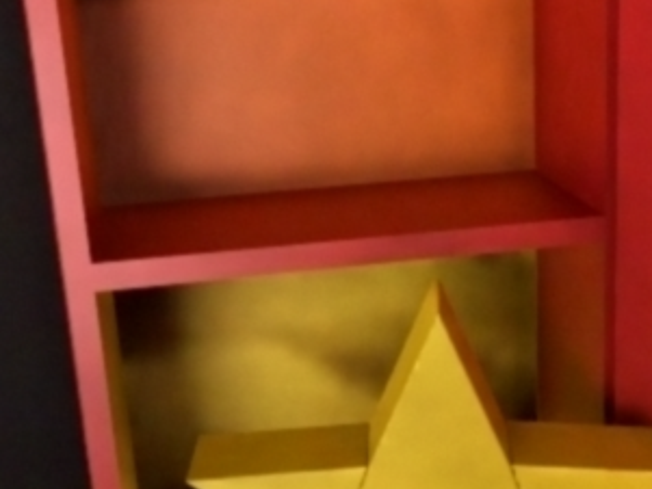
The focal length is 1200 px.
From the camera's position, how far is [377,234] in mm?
131

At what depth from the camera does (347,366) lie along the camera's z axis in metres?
0.162

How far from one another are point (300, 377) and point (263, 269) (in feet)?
0.119

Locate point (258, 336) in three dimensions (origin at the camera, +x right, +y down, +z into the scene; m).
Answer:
(-0.009, 0.012, 0.160)

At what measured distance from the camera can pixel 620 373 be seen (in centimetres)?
13.4

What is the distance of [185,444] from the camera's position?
162 millimetres

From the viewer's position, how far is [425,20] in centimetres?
15.2

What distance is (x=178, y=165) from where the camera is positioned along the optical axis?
0.500 ft

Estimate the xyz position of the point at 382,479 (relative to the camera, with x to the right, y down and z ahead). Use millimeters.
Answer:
(6, 24, 124)

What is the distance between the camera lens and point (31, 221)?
0.156 m

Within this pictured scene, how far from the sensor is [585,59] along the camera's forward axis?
0.442 feet

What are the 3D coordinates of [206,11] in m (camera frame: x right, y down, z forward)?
(-0.014, -0.028, 0.148)

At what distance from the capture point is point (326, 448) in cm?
12.8
